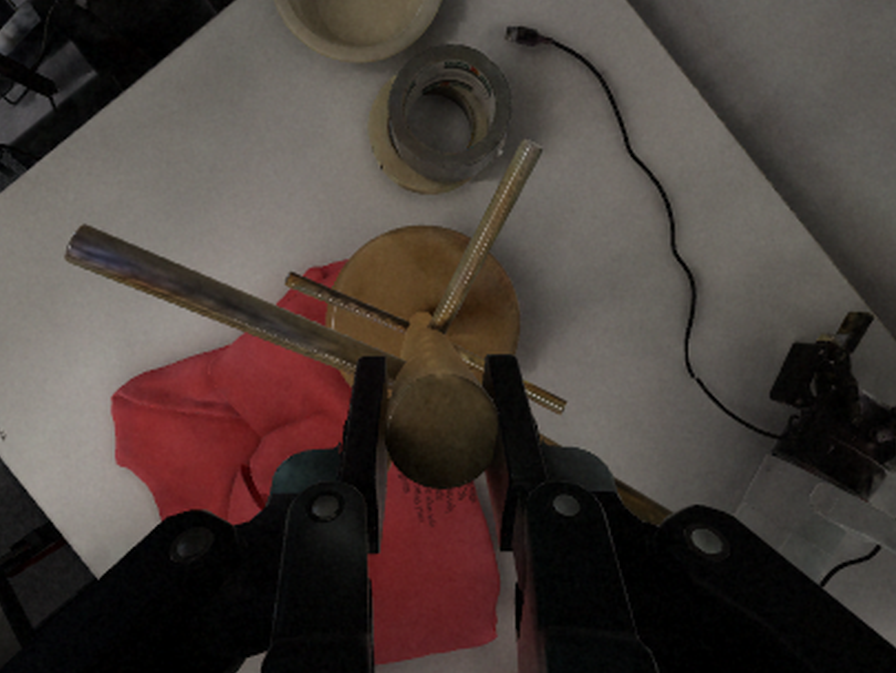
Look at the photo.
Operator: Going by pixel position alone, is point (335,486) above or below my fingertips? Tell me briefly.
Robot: In the shot, point (335,486) is below the fingertips.
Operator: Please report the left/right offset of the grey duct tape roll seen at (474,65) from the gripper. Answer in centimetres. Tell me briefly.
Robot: Should be 4.3 cm right.
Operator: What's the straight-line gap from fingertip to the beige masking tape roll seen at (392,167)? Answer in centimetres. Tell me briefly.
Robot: 38.7 cm away.
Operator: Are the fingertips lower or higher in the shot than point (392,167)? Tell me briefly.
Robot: In the shot, the fingertips appear lower than point (392,167).
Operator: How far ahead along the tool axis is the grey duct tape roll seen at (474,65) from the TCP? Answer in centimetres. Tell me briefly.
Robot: 37.5 cm forward.
